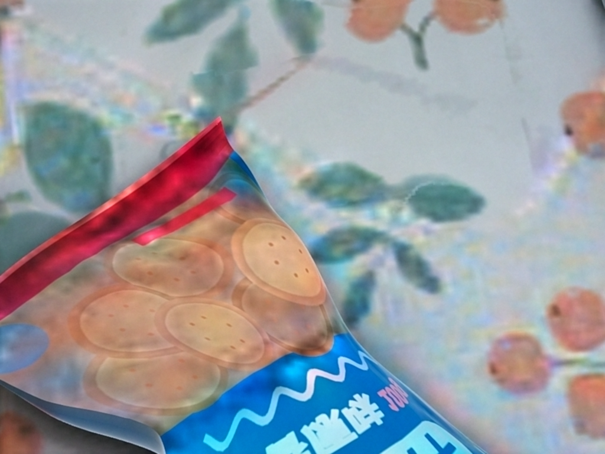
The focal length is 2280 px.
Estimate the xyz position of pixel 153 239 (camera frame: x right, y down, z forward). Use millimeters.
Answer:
(-45, 4, 683)

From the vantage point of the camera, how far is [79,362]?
64.6cm

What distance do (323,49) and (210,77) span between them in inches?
1.51

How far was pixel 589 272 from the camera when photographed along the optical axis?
2.317 feet

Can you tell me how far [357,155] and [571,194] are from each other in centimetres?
6.9

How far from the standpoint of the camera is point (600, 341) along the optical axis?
0.694 m

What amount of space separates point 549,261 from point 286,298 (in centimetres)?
9.4

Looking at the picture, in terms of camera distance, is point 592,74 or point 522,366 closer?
point 522,366

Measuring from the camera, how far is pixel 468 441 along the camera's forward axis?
25.81 inches

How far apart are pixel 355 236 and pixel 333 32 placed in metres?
0.077

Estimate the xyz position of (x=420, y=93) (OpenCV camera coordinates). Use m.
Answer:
(0.038, -0.043, 0.737)

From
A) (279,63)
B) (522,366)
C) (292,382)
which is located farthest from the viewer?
(279,63)

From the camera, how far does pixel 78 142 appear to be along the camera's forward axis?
2.372ft

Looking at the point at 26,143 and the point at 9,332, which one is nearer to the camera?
the point at 9,332

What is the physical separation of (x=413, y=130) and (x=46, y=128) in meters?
0.117

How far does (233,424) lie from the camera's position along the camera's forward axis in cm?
62.6

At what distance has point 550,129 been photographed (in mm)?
731

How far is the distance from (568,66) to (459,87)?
0.037 metres

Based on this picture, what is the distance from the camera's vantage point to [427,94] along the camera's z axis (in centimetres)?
73.7

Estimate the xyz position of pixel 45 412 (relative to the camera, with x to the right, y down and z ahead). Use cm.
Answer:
(-7.3, 5.3, 64.9)

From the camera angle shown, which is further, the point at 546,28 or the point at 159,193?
the point at 546,28

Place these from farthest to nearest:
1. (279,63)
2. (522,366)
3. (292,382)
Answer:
1. (279,63)
2. (522,366)
3. (292,382)

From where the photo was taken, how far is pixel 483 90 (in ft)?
2.421
